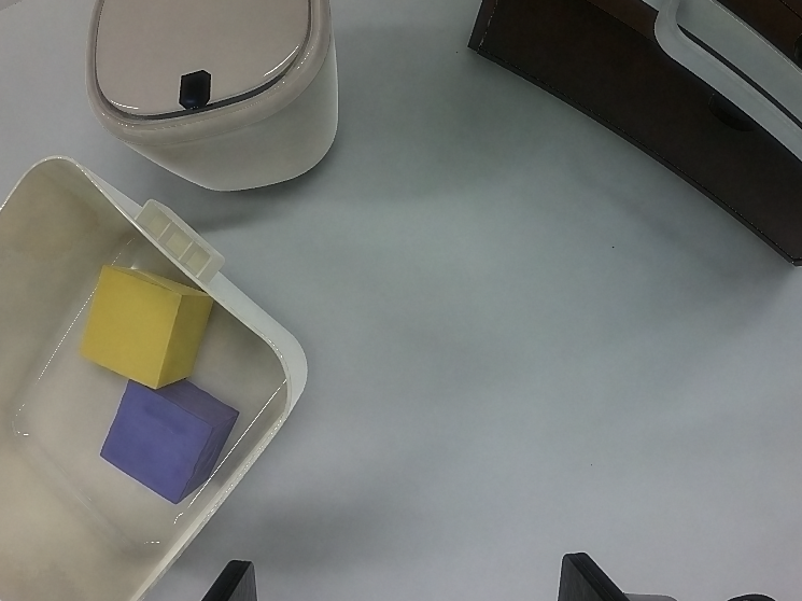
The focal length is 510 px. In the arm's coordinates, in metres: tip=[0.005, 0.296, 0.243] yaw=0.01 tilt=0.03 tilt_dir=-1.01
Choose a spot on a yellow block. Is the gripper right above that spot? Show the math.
Yellow block: pixel (125, 319)
Spot straight below the gripper: (391, 429)
Offset right in the image ≈ -0.162 m
Offset up in the image ≈ 0.076 m
Image right, in the arm's axes = (cos(yaw), sin(yaw)) = (cos(0.01), sin(0.01)) = (1.000, 0.010)
Image up, in the arm's axes = (-sin(yaw), cos(yaw)) = (-0.010, 1.000)
Move = offset right × image right + offset up × image up = -0.162 × (1.000, 0.010) + 0.076 × (-0.010, 1.000) = (-0.163, 0.074) m
Target = tip + move = (0.005, 0.296) + (-0.163, 0.074) = (-0.158, 0.370) m
Length of the move = √((-0.163)² + 0.074²) = 0.179 m
Lined up (within 0.02 m)? 0.179 ≥ 0.02, so no
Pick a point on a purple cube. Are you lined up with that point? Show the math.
Purple cube: pixel (144, 428)
Spot straight below the gripper: (391, 429)
Offset right in the image ≈ -0.152 m
Offset up in the image ≈ 0.010 m
Image right, in the arm's axes = (cos(yaw), sin(yaw)) = (cos(0.01), sin(0.01)) = (1.000, 0.010)
Image up, in the arm's axes = (-sin(yaw), cos(yaw)) = (-0.010, 1.000)
Move = offset right × image right + offset up × image up = -0.152 × (1.000, 0.010) + 0.010 × (-0.010, 1.000) = (-0.152, 0.008) m
Target = tip + move = (0.005, 0.296) + (-0.152, 0.008) = (-0.147, 0.304) m
Length of the move = √((-0.152)² + 0.008²) = 0.152 m
Lined up (within 0.02 m)? 0.152 ≥ 0.02, so no
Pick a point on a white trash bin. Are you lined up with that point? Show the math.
White trash bin: pixel (214, 83)
Spot straight below the gripper: (391, 429)
Offset right in the image ≈ -0.085 m
Offset up in the image ≈ 0.185 m
Image right, in the arm's axes = (cos(yaw), sin(yaw)) = (cos(0.01), sin(0.01)) = (1.000, 0.010)
Image up, in the arm's axes = (-sin(yaw), cos(yaw)) = (-0.010, 1.000)
Move = offset right × image right + offset up × image up = -0.085 × (1.000, 0.010) + 0.185 × (-0.010, 1.000) = (-0.087, 0.184) m
Target = tip + move = (0.005, 0.296) + (-0.087, 0.184) = (-0.082, 0.480) m
Length of the move = √((-0.087)² + 0.184²) = 0.204 m
Lined up (within 0.02 m)? 0.204 ≥ 0.02, so no
